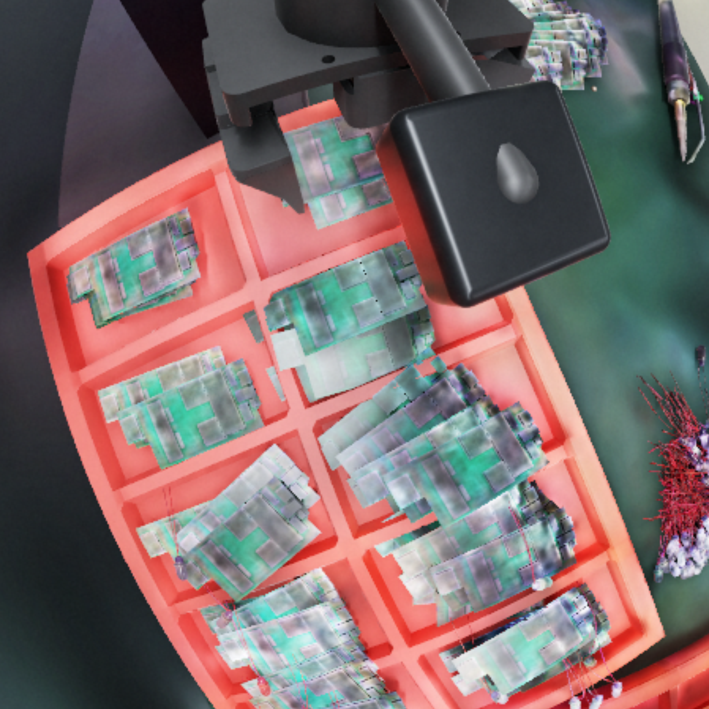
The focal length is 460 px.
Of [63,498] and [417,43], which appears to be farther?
[63,498]

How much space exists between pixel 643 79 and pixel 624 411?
26.0 centimetres

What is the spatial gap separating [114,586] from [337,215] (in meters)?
0.292

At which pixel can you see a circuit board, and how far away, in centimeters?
[212, 423], 23.5 centimeters

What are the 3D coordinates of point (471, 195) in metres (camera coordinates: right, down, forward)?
(0.022, -0.030, 0.080)

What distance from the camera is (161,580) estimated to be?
237 millimetres

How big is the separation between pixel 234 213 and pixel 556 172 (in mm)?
190

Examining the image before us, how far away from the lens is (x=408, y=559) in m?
0.227

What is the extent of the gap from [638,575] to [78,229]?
1.279 feet

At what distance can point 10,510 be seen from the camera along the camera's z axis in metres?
0.274

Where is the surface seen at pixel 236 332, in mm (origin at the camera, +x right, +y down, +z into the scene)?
(-65, -11, 246)

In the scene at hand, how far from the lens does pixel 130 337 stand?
0.243 metres

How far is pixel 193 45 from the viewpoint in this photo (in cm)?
17.2

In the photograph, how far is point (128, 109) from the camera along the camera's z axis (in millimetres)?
255

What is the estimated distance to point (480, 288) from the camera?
0.274ft

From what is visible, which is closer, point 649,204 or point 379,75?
point 379,75

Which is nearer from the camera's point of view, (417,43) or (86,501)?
(417,43)

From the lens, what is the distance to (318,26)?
0.338ft
